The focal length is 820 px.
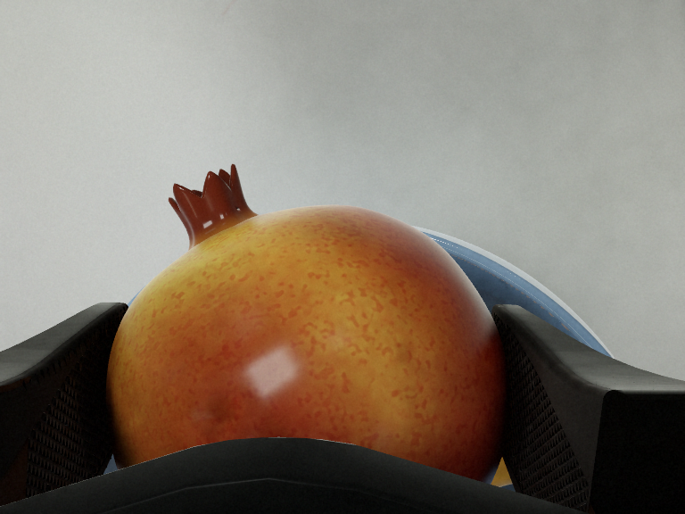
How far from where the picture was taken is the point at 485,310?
6.03 inches

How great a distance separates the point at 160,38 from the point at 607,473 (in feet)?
0.958

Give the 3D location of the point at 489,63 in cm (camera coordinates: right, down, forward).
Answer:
(5.5, -7.2, 30.7)

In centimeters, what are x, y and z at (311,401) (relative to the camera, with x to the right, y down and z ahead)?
(-0.5, 2.2, 12.5)

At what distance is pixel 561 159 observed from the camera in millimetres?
305

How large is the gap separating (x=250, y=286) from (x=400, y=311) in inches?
0.97

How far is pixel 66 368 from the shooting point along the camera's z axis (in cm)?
13.7

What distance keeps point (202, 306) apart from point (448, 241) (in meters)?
0.103

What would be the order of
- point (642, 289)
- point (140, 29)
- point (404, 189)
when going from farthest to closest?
point (140, 29), point (404, 189), point (642, 289)

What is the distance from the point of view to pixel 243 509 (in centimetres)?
7.8

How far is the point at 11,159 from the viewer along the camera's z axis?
1.263ft

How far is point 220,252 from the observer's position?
5.60 inches

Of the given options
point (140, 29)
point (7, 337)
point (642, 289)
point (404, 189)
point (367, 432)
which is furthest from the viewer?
point (7, 337)

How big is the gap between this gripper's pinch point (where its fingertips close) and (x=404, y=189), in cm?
16.2

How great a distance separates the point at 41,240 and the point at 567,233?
24.1cm

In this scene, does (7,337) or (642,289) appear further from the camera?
(7,337)

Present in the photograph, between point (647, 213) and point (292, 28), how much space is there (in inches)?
6.07

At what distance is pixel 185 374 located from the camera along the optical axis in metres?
0.130

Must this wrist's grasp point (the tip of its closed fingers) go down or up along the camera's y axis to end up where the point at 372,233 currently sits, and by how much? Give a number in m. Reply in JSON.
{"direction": "up", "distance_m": 0.024}

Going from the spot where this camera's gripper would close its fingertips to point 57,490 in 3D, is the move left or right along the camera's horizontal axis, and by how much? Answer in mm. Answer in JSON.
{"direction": "left", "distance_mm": 23}

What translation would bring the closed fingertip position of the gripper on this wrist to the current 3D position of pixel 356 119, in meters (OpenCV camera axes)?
(0.012, -0.075, 0.152)

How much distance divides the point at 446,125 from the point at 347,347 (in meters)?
0.203

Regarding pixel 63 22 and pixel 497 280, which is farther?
pixel 63 22

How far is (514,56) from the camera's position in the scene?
0.995 ft

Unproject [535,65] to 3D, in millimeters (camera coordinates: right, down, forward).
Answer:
(71, -70, 302)

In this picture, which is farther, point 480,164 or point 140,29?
point 140,29

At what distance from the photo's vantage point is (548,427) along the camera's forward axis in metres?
0.131
